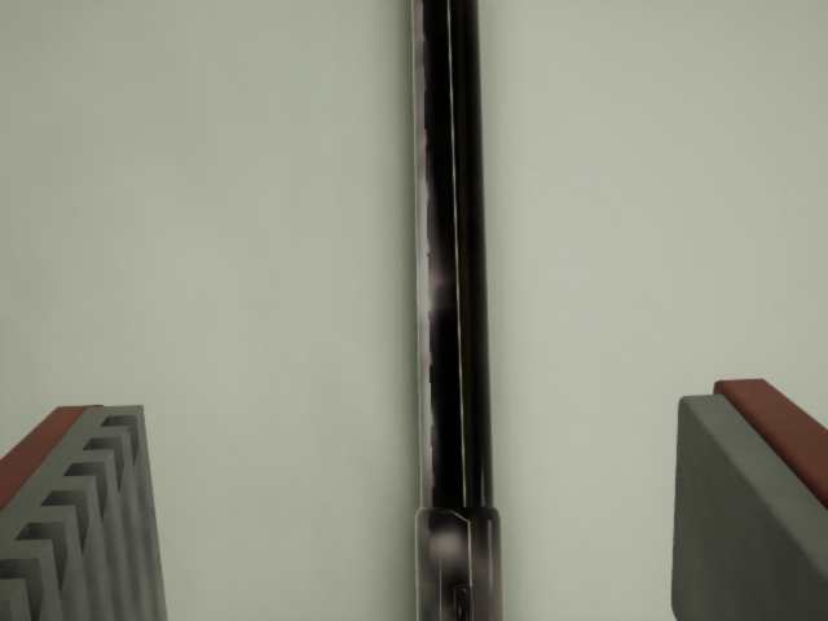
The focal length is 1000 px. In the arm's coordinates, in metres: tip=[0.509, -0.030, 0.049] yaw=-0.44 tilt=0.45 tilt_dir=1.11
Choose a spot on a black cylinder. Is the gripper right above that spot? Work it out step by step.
Black cylinder: pixel (450, 528)
Going straight down, the gripper lands at: (408, 500)
Error right in the picture ≈ 0.006 m
Error up in the picture ≈ -0.004 m
Picture right, in the arm's axes = (cos(yaw), sin(yaw)) = (cos(-0.44), sin(-0.44)) = (0.905, -0.426)
Picture up, in the arm's axes = (-sin(yaw), cos(yaw)) = (0.426, 0.905)
Move = error right · picture right + error up · picture up = 0.006 · (0.905, -0.426) + (-0.004) · (0.426, 0.905) = (0.004, -0.006) m
Goal = tip + move = (0.509, -0.030) + (0.004, -0.006) = (0.513, -0.036) m
Distance to move = √(0.004² + (-0.006)²) = 0.007 m
Lined up (within 0.02 m)? 0.007 < 0.02, so yes
